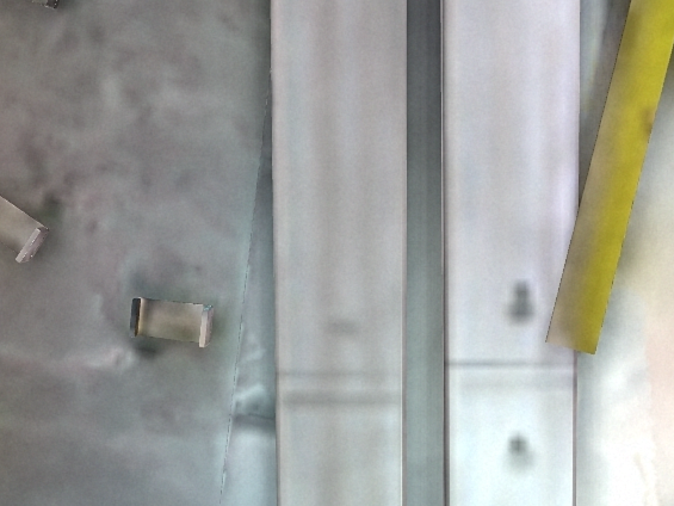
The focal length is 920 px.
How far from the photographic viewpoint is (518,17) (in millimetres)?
173

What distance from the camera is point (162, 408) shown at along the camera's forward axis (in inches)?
7.68

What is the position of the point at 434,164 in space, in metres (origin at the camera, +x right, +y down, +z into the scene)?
(0.020, -0.018, 0.187)

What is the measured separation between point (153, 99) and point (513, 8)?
0.07m

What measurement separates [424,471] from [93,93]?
0.10 metres

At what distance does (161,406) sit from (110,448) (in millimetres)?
14

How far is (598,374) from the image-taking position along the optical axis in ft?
0.61

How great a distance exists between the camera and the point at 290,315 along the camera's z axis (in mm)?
181

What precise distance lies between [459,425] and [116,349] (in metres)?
0.07

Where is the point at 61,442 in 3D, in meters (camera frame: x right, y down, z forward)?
(-0.058, 0.040, 0.197)

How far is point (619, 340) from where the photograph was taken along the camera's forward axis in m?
0.19

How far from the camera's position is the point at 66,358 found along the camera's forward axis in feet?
0.64

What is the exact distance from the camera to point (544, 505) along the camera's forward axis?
18.0 centimetres

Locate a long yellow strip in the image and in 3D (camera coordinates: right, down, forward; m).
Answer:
[648,2], at (0.059, -0.047, 0.171)

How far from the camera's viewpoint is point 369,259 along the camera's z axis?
7.04 inches
